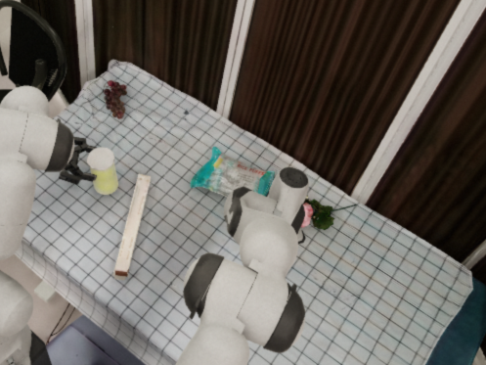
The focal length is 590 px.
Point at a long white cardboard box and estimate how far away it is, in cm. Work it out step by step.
Pixel: (130, 229)
Opposite edges: (119, 279), (146, 175)
Size in pixels = √((146 − 119)² + (279 − 175)²) = 107 px
Physical size ≈ 33.1 cm
Depth = focal length × physical size / size in pixels = 590 × 33.1 / 107 = 182.5 cm
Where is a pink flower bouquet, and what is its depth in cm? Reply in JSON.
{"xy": [323, 224], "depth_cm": 173.9}
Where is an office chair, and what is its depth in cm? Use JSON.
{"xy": [33, 50], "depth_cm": 214.8}
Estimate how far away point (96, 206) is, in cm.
177.6
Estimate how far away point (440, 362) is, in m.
1.55
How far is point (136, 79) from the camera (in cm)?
210.6
